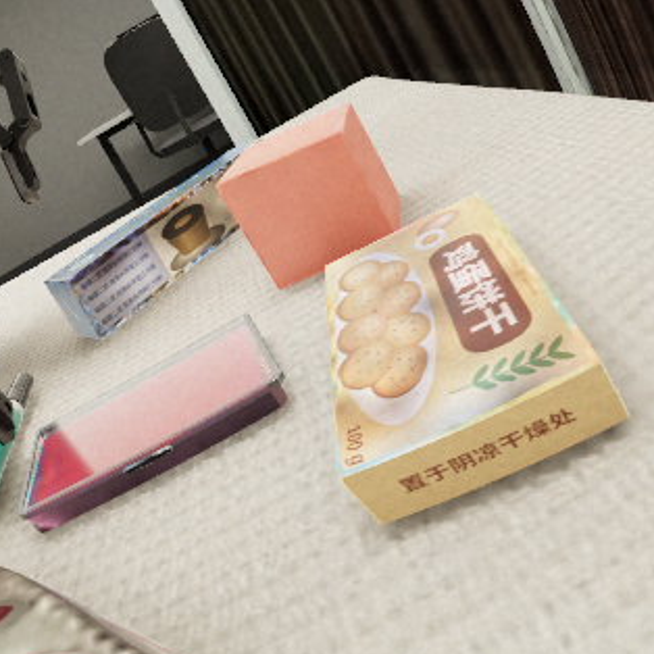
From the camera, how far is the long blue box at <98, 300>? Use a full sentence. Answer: The range from the camera to the long blue box at <98, 300> is 18.2 in.
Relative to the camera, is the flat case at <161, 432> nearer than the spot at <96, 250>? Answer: yes
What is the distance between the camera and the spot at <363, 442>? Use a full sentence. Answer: The spot at <363, 442> has a depth from the camera of 7.7 in.
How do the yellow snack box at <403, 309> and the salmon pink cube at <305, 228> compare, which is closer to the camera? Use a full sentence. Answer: The nearer to the camera, of the yellow snack box at <403, 309> and the salmon pink cube at <305, 228>, is the yellow snack box.
